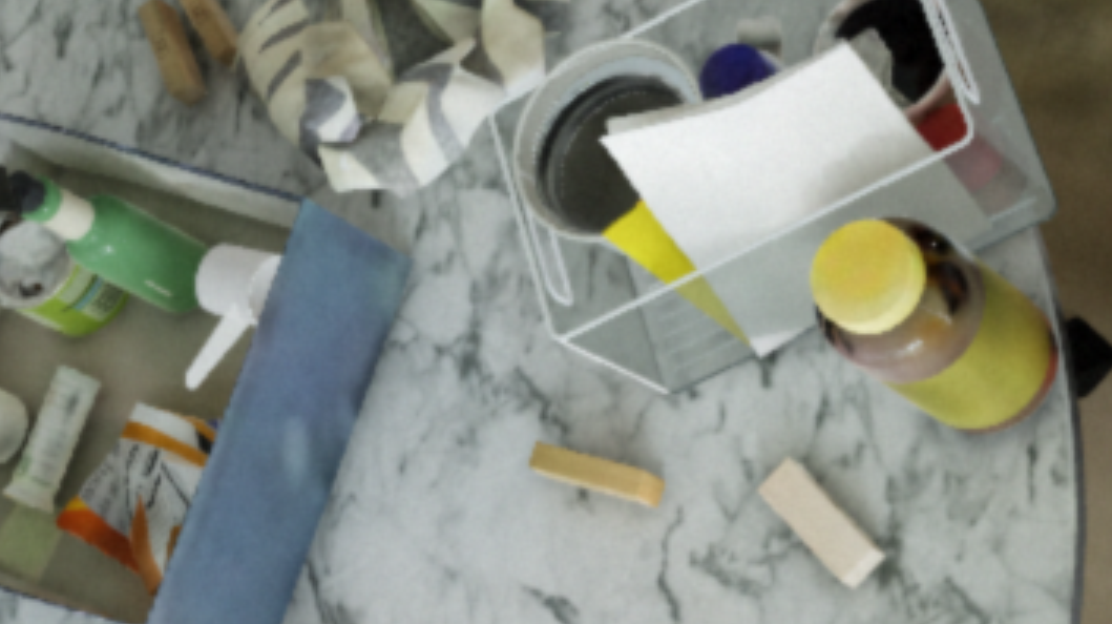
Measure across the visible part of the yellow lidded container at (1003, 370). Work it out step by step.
True size ≈ 7.8 cm
Edge pixels: (897, 393), (988, 268)
Size in pixels = √((988 - 897)² + (393 - 268)²) = 155 px
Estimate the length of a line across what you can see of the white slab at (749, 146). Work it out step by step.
True size ≈ 13.6 cm
Edge pixels: (642, 199), (878, 84)
Size in pixels = √((878 - 642)² + (199 - 84)²) = 263 px
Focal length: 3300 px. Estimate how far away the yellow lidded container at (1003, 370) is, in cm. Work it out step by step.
Distance = focal length · true size / size in pixels = 3300 · 7.8 / 155 = 166.1 cm
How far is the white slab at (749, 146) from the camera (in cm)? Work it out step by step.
Distance = focal length · true size / size in pixels = 3300 · 13.6 / 263 = 170.6 cm
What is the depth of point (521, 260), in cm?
194.2
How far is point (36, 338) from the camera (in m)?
2.14
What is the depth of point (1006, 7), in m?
2.66
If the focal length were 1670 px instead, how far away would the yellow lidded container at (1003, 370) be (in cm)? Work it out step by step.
Distance = focal length · true size / size in pixels = 1670 · 7.8 / 155 = 84.0 cm
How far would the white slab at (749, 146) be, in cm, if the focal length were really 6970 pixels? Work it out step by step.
Distance = focal length · true size / size in pixels = 6970 · 13.6 / 263 = 360.4 cm
